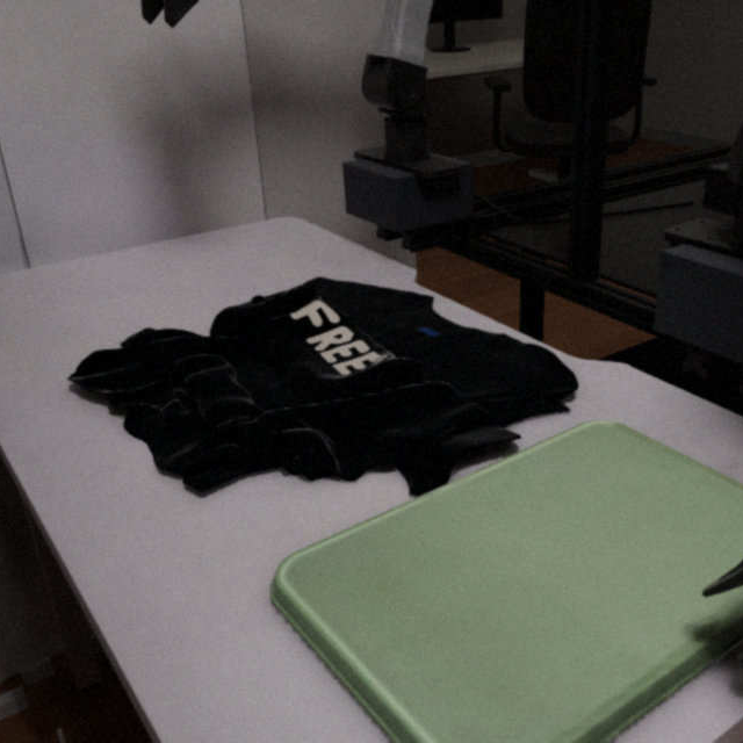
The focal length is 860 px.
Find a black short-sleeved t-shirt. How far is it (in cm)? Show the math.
Location: (204, 409)
Edge pixels: (68, 380), (575, 391)
Span in the image = sqrt((575 - 68)^2 + (391 - 380)^2) = 507 px
Real span: about 53.2 cm
Distance = focal length * real span / span in the image = 860 * 53.2 / 507 = 90.2 cm
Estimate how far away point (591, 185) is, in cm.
108.6
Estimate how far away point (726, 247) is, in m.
0.834
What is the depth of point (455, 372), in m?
0.944
